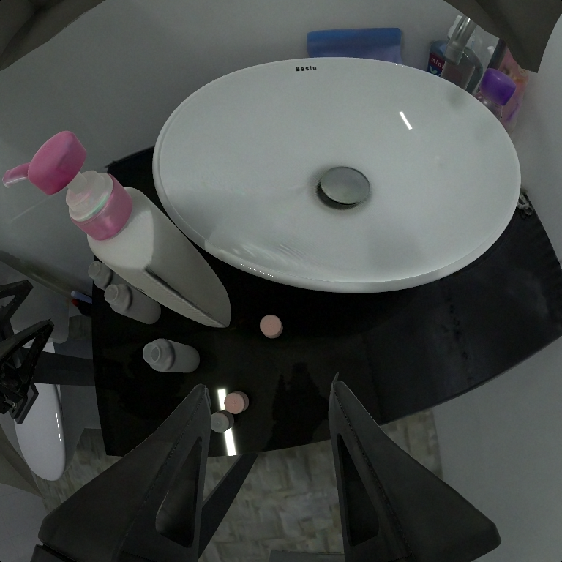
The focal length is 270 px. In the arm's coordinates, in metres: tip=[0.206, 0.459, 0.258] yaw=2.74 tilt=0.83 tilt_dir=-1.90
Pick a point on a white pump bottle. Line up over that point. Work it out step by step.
White pump bottle: pixel (153, 268)
Where the gripper would land: (289, 379)
Error right in the image ≈ -0.073 m
Error up in the image ≈ 0.066 m
Image right, in the arm's axes = (cos(yaw), sin(yaw)) = (cos(2.74), sin(2.74)) = (-0.920, 0.391)
Image up, in the arm's axes = (-sin(yaw), cos(yaw)) = (-0.391, -0.920)
Move = error right × image right + error up × image up = -0.073 × (-0.920, 0.391) + 0.066 × (-0.391, -0.920) = (0.041, -0.089) m
New position = tip + move = (0.206, 0.459) + (0.041, -0.089) = (0.247, 0.370) m
Distance to move = √(0.041² + (-0.089)²) = 0.098 m
Lined up to begin with (within 0.02 m)? 0.098 ≥ 0.02, so no
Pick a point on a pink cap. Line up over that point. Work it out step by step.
Pink cap: pixel (272, 326)
Where the gripper would land: (289, 379)
Error right in the image ≈ -0.018 m
Error up in the image ≈ 0.058 m
Image right, in the arm's axes = (cos(yaw), sin(yaw)) = (cos(2.74), sin(2.74)) = (-0.920, 0.391)
Image up, in the arm's axes = (-sin(yaw), cos(yaw)) = (-0.391, -0.920)
Move = error right × image right + error up × image up = -0.018 × (-0.920, 0.391) + 0.058 × (-0.391, -0.920) = (-0.006, -0.060) m
New position = tip + move = (0.206, 0.459) + (-0.006, -0.060) = (0.200, 0.399) m
Distance to move = √((-0.006)² + (-0.060)²) = 0.060 m
Lined up to begin with (within 0.02 m)? 0.060 ≥ 0.02, so no
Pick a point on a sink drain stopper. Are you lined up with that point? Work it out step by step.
Sink drain stopper: pixel (353, 187)
Where the gripper would land: (289, 379)
Error right in the image ≈ 0.087 m
Error up in the image ≈ 0.233 m
Image right, in the arm's axes = (cos(yaw), sin(yaw)) = (cos(2.74), sin(2.74)) = (-0.920, 0.391)
Image up, in the arm's axes = (-sin(yaw), cos(yaw)) = (-0.391, -0.920)
Move = error right × image right + error up × image up = 0.087 × (-0.920, 0.391) + 0.233 × (-0.391, -0.920) = (-0.171, -0.180) m
New position = tip + move = (0.206, 0.459) + (-0.171, -0.180) = (0.035, 0.279) m
Distance to move = √((-0.171)² + (-0.180)²) = 0.248 m
Lined up (within 0.02 m)? 0.248 ≥ 0.02, so no
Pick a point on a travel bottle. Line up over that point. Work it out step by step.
Travel bottle: pixel (141, 306)
Where the gripper would land: (289, 379)
Error right in the image ≈ -0.163 m
Error up in the image ≈ 0.072 m
Image right, in the arm's axes = (cos(yaw), sin(yaw)) = (cos(2.74), sin(2.74)) = (-0.920, 0.391)
Image up, in the arm's axes = (-sin(yaw), cos(yaw)) = (-0.391, -0.920)
Move = error right × image right + error up × image up = -0.163 × (-0.920, 0.391) + 0.072 × (-0.391, -0.920) = (0.122, -0.130) m
New position = tip + move = (0.206, 0.459) + (0.122, -0.130) = (0.328, 0.329) m
Distance to move = √(0.122² + (-0.130)²) = 0.178 m
Lined up to begin with (within 0.02 m)? 0.178 ≥ 0.02, so no
